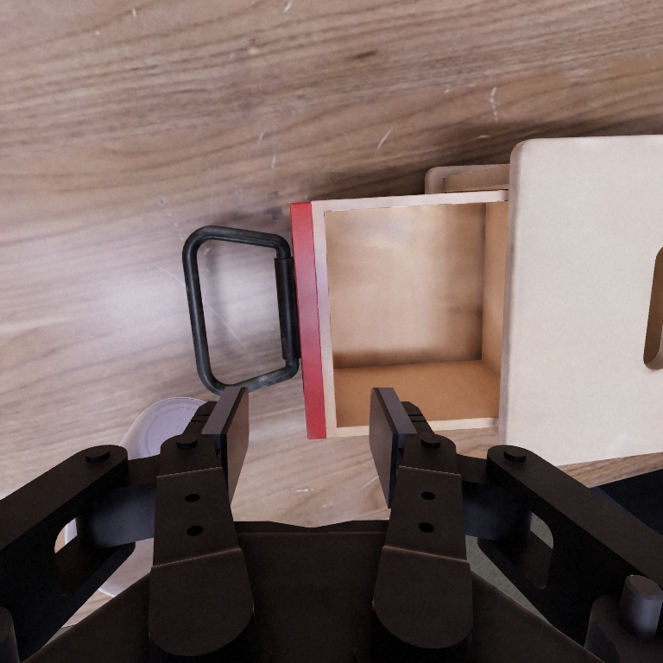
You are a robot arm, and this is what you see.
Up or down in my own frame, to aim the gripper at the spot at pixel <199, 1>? up
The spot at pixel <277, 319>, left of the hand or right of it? left
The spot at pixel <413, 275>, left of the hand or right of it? right
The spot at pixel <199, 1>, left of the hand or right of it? left
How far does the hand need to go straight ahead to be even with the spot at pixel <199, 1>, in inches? 5.9 inches
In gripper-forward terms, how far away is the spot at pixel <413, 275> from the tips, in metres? 0.152 metres
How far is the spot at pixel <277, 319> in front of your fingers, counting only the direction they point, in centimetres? 15.3 centimetres
